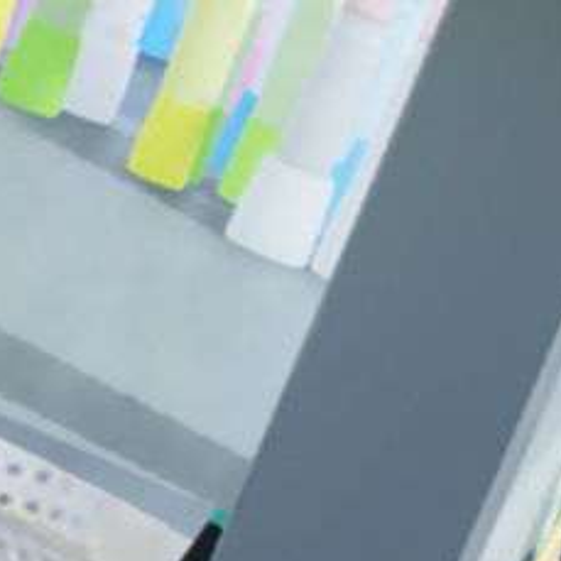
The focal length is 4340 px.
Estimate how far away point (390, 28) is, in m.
1.036
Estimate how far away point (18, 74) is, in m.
1.070
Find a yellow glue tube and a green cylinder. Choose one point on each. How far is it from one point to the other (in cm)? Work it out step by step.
Yellow glue tube: pixel (202, 89), depth ~ 103.8 cm
Green cylinder: pixel (40, 64), depth ~ 106.9 cm
Gap across the image ~ 4.2 cm
Depth gap = 106.9 - 103.8 = 3.1 cm
Distance = sqrt(gap across the image**2 + depth gap**2) = sqrt(4.2**2 + 3.1**2) = 5.2 cm
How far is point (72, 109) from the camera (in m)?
1.098
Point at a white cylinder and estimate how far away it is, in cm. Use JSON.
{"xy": [322, 118], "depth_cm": 99.7}
